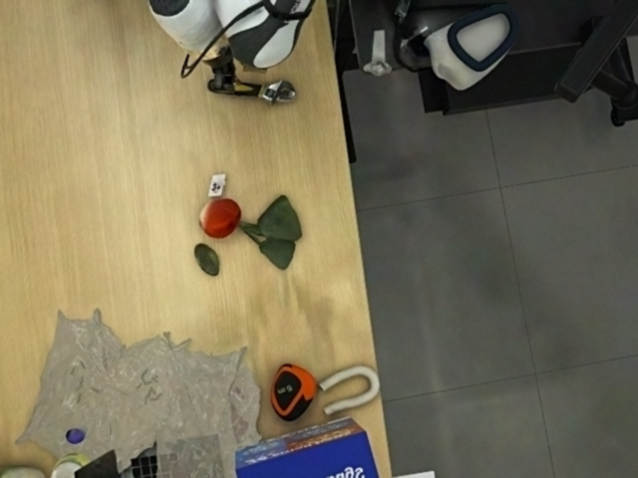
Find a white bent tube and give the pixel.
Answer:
(330, 382)

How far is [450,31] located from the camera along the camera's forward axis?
59.37 inches

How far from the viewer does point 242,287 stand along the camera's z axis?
63.35 inches

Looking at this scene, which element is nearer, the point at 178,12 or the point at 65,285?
the point at 178,12

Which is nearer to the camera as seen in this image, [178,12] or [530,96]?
[178,12]

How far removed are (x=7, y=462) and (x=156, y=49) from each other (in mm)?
827

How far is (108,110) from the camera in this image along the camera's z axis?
5.289 ft

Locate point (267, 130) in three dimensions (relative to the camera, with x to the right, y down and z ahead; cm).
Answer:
(-10.0, -21.0, 163.8)

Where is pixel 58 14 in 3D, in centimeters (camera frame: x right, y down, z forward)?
(-50.3, -43.4, 161.8)

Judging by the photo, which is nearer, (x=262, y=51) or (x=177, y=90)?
(x=262, y=51)

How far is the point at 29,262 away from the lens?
1575 mm

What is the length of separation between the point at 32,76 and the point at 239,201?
1.520 ft

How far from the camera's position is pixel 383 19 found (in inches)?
62.60

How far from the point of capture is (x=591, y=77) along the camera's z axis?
1060mm

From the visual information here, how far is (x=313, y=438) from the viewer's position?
57.92 inches

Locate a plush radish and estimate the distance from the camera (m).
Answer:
[270, 224], 1.613 m

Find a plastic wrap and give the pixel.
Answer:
(121, 400)

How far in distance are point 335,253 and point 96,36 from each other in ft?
2.050

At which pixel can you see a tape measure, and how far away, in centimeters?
(296, 392), 156.7 centimeters

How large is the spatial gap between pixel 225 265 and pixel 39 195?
0.376 metres

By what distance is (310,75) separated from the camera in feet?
5.430
